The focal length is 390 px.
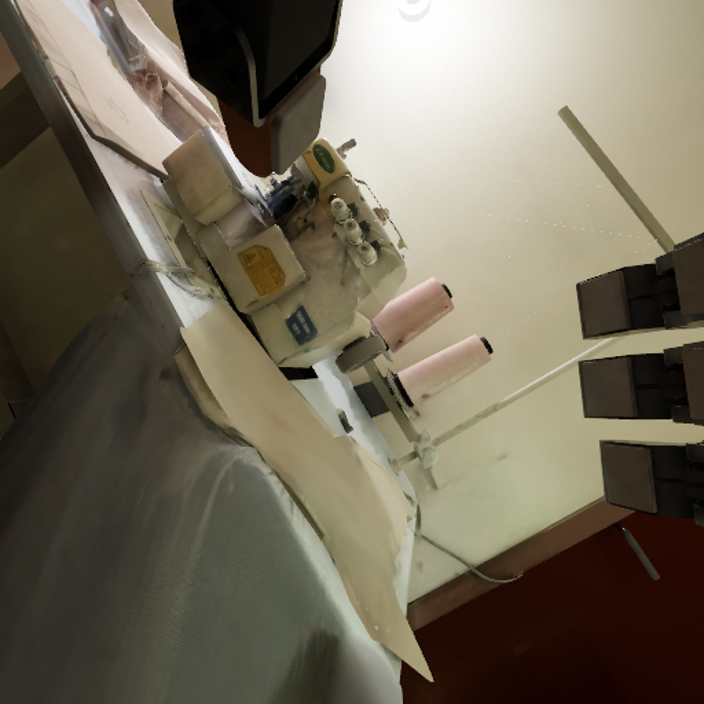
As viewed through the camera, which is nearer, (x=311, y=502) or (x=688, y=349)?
(x=688, y=349)

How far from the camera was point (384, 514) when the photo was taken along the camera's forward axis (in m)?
0.496

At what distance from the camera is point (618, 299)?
0.574 ft

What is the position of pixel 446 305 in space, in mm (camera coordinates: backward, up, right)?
(-748, 88, 180)

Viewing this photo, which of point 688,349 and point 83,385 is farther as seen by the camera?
point 83,385

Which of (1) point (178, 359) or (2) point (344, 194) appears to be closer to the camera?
(1) point (178, 359)

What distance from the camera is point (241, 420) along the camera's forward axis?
0.345 m

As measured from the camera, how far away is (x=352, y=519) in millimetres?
392

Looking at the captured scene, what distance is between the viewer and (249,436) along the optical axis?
0.342m

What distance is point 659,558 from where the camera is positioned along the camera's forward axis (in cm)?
88.8

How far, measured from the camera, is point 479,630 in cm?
94.7

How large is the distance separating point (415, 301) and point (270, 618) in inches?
22.14

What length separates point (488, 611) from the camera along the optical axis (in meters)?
0.946

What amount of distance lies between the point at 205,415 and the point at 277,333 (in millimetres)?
183

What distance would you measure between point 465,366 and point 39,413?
60.0 cm

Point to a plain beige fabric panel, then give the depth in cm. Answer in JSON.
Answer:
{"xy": [241, 374], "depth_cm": 38.9}

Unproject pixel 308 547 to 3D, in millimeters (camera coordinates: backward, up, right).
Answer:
(-329, -165, -36)

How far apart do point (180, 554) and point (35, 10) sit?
2.015 ft
